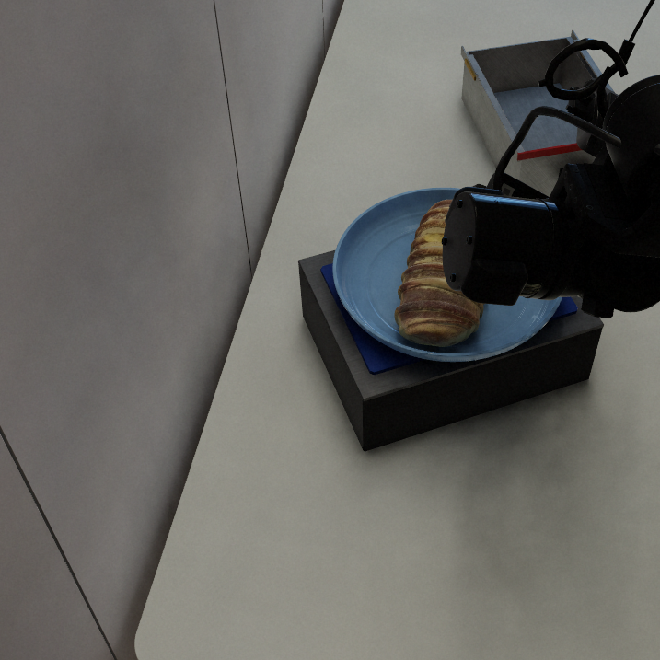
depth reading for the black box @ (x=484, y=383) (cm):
82
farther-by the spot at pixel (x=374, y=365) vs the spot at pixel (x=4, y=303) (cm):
29
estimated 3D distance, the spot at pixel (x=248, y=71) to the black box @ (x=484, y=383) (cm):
35
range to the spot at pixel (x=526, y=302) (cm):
83
